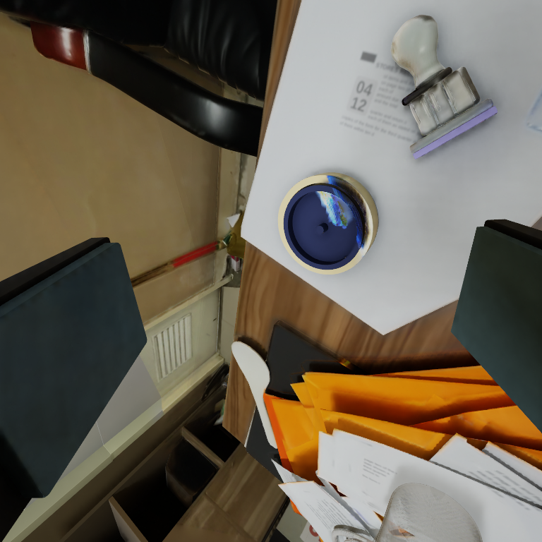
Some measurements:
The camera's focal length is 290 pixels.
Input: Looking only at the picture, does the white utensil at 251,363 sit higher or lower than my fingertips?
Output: The white utensil at 251,363 is lower in the picture.
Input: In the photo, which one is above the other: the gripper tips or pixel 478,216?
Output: Pixel 478,216 appears above the gripper tips in the photo.
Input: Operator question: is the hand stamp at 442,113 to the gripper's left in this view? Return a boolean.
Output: false
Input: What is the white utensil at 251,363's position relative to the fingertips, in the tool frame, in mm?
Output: It's 38 millimeters to the left, 255 millimeters down and 253 millimeters forward.
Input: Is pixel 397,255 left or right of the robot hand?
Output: Looks like right.
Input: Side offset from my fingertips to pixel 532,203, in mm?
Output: Estimate: 158 millimeters to the right.
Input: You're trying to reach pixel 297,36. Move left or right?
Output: Right.
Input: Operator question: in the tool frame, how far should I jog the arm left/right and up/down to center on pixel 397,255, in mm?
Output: To center pixel 397,255 on the tool axis, the gripper moves 98 millimeters to the right and 56 millimeters down.
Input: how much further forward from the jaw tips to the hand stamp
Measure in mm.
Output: Around 136 millimeters forward.
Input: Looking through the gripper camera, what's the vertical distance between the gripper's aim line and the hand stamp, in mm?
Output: I'd say 47 millimeters up.
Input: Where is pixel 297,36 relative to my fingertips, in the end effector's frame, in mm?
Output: In the end effector's own frame, reaching pixel 297,36 takes a move of 10 millimeters to the right, 106 millimeters up and 219 millimeters forward.
